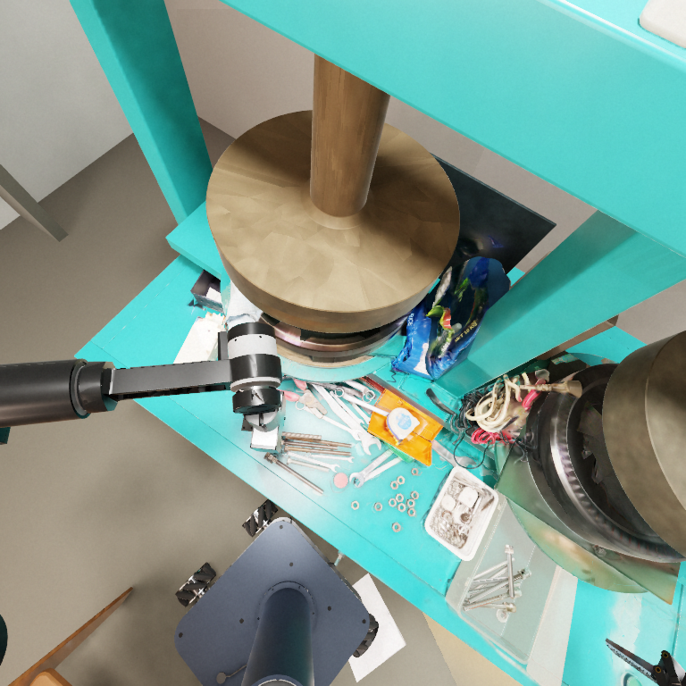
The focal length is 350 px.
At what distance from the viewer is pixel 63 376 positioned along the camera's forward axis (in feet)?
1.19

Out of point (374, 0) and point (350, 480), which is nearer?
point (374, 0)

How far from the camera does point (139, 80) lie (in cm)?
57.8

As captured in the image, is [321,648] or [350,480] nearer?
[350,480]

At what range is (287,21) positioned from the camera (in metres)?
0.31

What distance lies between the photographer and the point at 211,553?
1.45 meters

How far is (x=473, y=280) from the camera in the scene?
0.75m

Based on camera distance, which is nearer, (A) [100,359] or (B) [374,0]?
(B) [374,0]

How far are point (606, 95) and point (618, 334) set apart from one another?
100.8 cm

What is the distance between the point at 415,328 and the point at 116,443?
58.73 inches

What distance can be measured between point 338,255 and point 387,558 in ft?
2.09

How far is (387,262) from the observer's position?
0.54 m

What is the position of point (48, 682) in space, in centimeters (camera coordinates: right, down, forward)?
(-77.7, 89.7, 93.4)

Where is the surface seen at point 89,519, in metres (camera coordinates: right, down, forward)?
(-1.031, 0.719, 1.441)

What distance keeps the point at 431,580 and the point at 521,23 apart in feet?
2.88

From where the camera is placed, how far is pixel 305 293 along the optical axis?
50.3 cm

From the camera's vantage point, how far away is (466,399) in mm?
733
